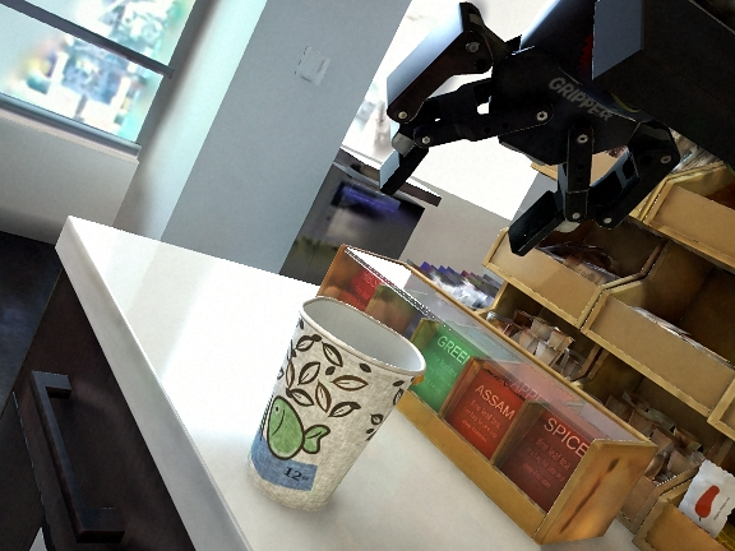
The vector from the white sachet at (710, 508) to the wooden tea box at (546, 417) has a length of 18.1 cm.
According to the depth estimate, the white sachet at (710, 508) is 63.1 cm from the camera.
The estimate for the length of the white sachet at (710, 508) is 5.4 cm.
